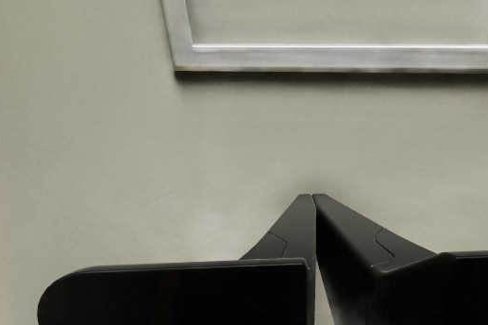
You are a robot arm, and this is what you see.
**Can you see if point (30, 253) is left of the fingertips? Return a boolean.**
true

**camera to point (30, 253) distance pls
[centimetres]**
about 13.8cm

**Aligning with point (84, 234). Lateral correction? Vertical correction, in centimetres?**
8.6cm to the left, then 1.8cm down

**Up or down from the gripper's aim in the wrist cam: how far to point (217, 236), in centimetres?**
1.6cm down

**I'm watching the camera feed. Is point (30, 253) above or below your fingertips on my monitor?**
below

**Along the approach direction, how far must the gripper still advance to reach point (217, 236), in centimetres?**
about 1.0cm

